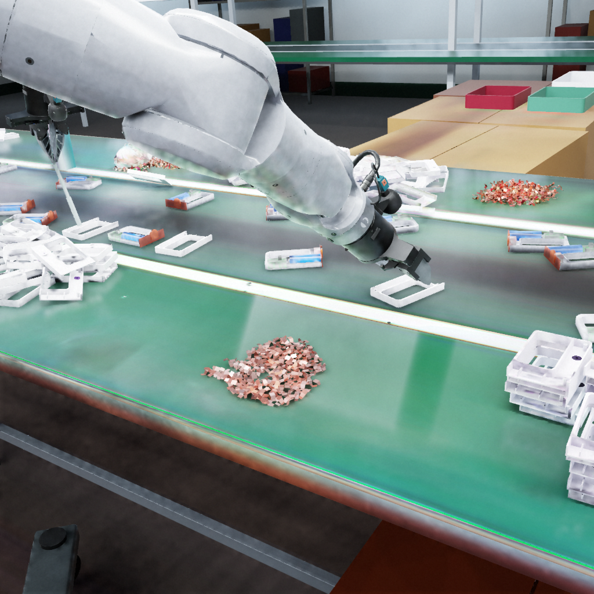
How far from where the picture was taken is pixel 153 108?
506mm

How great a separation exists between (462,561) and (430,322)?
31.2 cm

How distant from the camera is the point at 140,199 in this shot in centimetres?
159.5

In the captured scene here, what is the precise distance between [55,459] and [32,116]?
0.847 metres

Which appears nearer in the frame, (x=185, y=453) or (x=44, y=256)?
(x=44, y=256)

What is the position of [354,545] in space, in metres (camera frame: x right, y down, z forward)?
(0.133, 0.572, 1.562)

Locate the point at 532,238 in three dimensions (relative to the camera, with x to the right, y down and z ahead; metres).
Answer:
(0.408, -0.102, 1.177)

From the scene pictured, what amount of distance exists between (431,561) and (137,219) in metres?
0.931

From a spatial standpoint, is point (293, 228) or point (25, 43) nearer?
point (25, 43)

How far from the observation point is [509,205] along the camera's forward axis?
137.2 cm

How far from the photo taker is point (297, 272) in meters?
1.133

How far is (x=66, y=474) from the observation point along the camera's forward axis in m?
1.861

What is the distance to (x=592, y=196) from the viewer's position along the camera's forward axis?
4.554ft

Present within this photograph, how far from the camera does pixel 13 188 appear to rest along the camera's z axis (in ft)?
5.795

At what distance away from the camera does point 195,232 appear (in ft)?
4.440

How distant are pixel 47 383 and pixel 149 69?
535mm

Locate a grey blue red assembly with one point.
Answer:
(514, 245)

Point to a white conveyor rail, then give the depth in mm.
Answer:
(298, 299), 1032 mm

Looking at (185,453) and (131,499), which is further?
(185,453)
